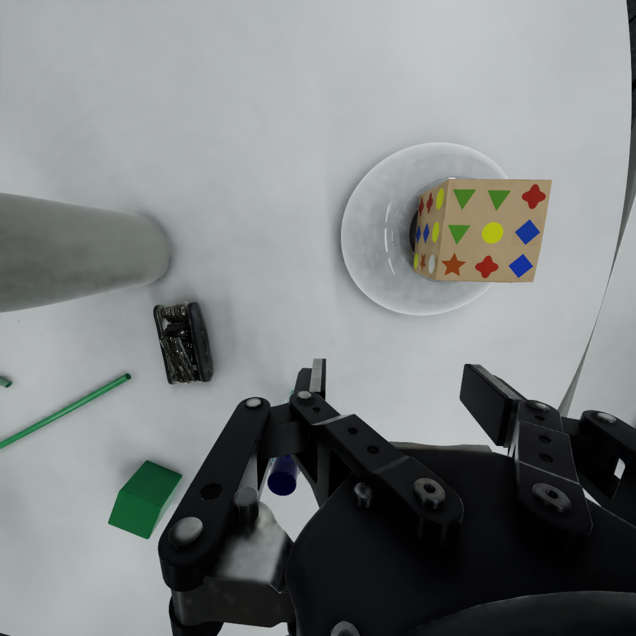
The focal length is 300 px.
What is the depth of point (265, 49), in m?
0.261
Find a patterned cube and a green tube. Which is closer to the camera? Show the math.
Patterned cube: at (511, 238), depth ~ 16.0 cm
Green tube: at (71, 407), depth ~ 34.9 cm
Comparison: 16.0 < 34.9
Answer: patterned cube
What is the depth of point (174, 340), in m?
0.287
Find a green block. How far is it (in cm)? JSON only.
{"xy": [140, 506], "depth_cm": 32.4}
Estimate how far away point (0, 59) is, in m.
0.273
